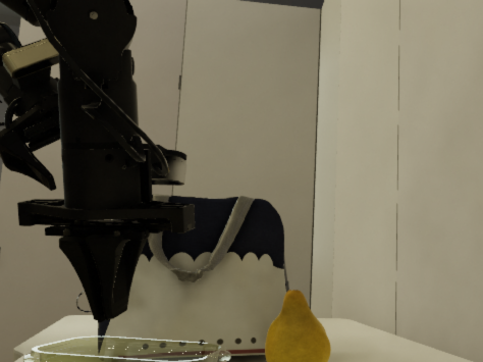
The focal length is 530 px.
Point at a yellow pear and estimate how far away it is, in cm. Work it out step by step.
Location: (287, 337)
Edge pixels: (269, 328), (323, 328)
Apparent size = 323 − 269 = 54 px
Actual size ≈ 6.1 cm
Distance from the camera = focal length × actual size / apparent size = 530 × 6.1 / 54 = 59.9 cm
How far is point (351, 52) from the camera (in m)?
1.406
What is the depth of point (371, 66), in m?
1.243
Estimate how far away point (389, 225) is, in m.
1.067
